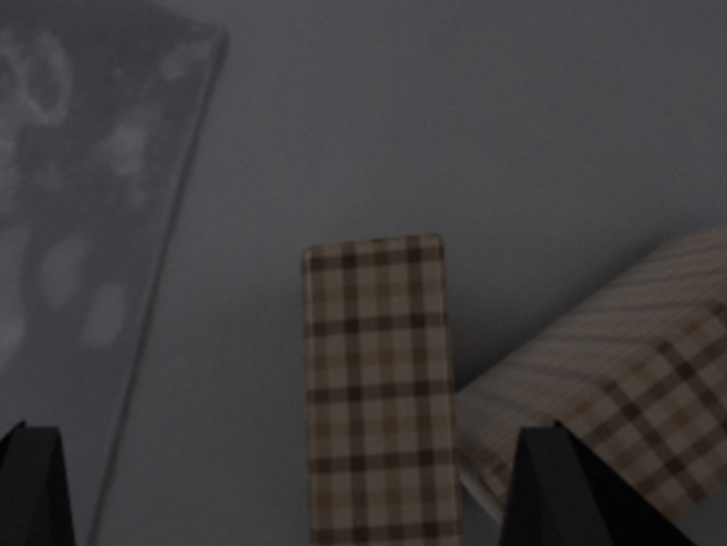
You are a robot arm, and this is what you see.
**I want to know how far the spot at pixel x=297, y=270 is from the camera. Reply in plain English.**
The depth is 296 mm.

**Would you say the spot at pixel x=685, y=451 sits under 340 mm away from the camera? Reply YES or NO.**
YES

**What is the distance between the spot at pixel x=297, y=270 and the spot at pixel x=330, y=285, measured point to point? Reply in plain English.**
I'd say 105 mm.

